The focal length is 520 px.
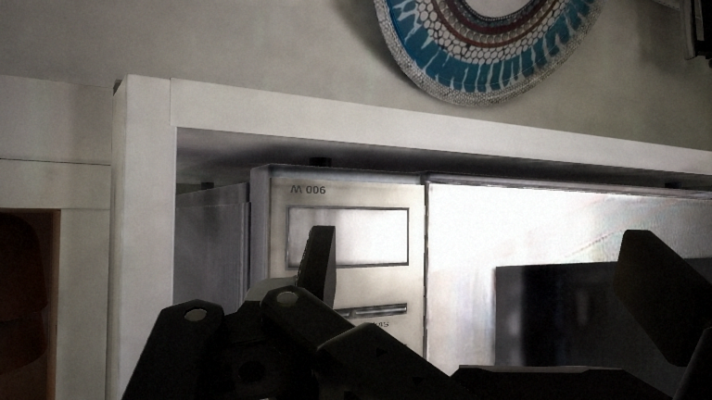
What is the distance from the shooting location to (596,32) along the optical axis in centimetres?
95.1

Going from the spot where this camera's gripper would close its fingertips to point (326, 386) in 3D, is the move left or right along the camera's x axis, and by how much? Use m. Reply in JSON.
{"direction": "left", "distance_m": 0.041}

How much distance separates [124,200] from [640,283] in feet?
0.563

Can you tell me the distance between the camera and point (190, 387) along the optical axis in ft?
0.286

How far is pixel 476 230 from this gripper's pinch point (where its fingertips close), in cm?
12.6

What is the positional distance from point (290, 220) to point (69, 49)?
1.338ft

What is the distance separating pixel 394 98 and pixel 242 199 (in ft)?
1.590

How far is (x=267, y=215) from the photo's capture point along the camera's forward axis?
23.3 centimetres

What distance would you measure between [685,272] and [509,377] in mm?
64

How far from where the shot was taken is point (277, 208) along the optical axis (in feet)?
0.764

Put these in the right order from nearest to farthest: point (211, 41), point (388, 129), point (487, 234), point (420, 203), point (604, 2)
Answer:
point (388, 129) → point (420, 203) → point (487, 234) → point (211, 41) → point (604, 2)

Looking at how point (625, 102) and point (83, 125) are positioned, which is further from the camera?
point (625, 102)

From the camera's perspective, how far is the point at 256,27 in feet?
2.012

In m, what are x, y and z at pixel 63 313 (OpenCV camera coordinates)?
(-0.113, 0.044, 0.200)

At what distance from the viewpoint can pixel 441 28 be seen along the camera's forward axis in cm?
71.0

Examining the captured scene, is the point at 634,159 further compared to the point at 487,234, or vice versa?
the point at 634,159

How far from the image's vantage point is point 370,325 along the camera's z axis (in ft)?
0.315

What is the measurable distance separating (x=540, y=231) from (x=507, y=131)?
6.9 cm

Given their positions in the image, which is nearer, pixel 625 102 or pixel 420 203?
pixel 420 203

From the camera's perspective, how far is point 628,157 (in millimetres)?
350

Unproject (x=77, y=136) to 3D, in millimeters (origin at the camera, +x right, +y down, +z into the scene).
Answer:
(-109, -25, 203)

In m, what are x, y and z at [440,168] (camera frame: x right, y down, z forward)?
(0.059, -0.022, 0.360)

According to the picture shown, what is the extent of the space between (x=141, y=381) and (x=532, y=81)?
822 millimetres

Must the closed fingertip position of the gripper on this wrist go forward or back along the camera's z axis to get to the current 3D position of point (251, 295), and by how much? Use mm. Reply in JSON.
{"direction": "back", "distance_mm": 46}

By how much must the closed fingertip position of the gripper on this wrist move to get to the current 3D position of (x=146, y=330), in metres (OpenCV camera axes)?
(-0.114, 0.036, 0.023)

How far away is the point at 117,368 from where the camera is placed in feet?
0.620

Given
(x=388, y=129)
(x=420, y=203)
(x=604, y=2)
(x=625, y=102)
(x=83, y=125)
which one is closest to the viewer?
(x=83, y=125)
